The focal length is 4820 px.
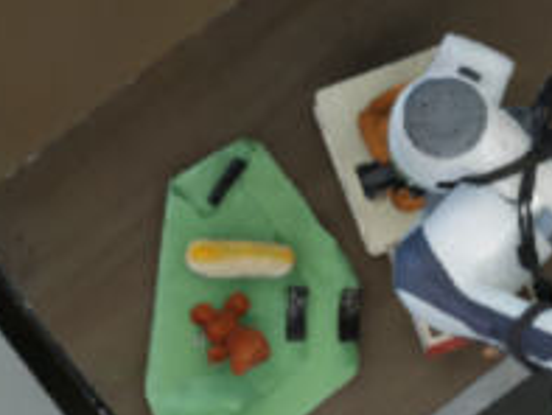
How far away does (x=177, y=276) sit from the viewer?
443.0cm

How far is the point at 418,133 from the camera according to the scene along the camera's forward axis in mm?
3886

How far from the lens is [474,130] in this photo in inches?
152.79

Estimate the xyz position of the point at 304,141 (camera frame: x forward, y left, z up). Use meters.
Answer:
(4.450, -0.026, 0.061)

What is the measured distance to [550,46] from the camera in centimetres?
446.1

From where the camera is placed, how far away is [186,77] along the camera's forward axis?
14.620ft

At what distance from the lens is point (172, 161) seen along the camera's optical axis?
444.7 cm

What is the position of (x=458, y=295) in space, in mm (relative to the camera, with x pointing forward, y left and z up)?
(3887, -147, -71)

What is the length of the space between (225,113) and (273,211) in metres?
0.102

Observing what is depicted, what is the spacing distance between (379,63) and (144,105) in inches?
8.70

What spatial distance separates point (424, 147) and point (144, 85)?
0.623 m

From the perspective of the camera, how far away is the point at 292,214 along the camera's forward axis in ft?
14.561

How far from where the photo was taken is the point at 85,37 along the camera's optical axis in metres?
4.333
